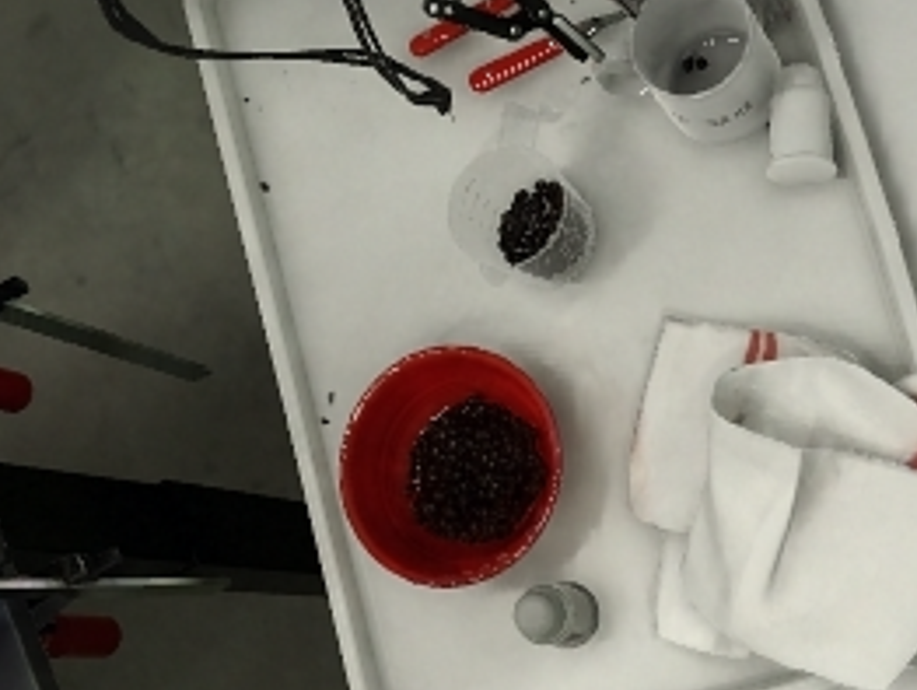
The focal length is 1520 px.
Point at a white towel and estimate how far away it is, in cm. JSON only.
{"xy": [750, 453], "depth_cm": 91.9}
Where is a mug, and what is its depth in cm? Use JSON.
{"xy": [719, 92], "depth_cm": 94.2}
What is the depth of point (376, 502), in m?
1.054
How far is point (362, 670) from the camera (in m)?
1.059
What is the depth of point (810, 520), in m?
0.936
